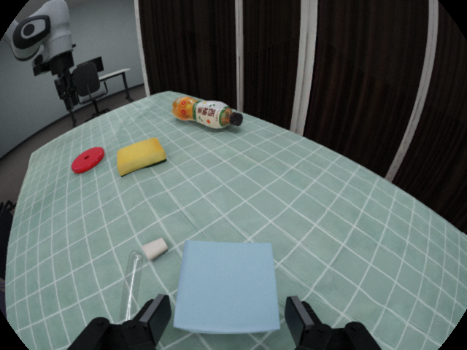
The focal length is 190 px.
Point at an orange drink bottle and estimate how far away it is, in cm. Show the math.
Pixel: (198, 109)
Endpoints: (199, 122), (205, 100)
Span in the image = √((205 - 199)² + (122 - 100)²) = 23 px
True span ≈ 5.4 cm
Distance from the camera = focal length · true span / span in the image = 190 · 5.4 / 23 = 44.6 cm
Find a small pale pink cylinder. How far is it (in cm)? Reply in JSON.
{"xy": [152, 249], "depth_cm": 18.3}
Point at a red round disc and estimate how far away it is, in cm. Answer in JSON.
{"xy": [98, 153], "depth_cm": 35.9}
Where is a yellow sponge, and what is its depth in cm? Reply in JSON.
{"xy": [133, 160], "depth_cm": 30.0}
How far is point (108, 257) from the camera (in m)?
0.185
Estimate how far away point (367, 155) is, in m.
0.613
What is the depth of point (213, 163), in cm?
33.1
